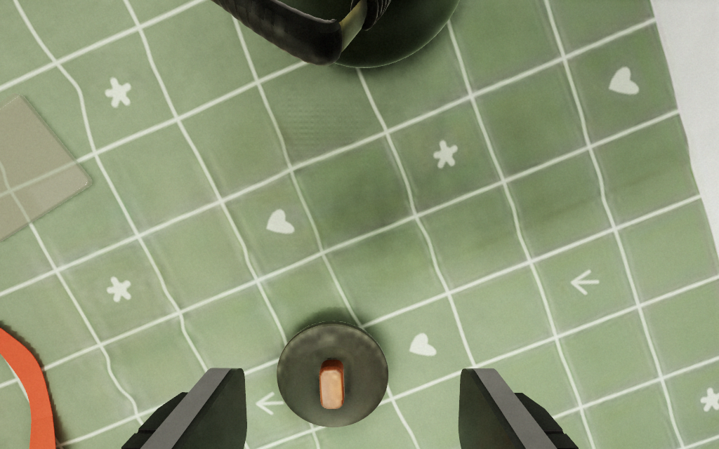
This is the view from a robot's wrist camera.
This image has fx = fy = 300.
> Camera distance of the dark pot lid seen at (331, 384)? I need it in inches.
Around 6 in
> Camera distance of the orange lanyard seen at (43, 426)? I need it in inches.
Around 7 in
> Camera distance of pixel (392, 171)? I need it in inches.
Around 6 in
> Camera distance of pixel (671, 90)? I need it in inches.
Around 6 in
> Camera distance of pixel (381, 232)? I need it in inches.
Around 6 in
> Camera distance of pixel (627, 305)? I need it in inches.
Around 7 in
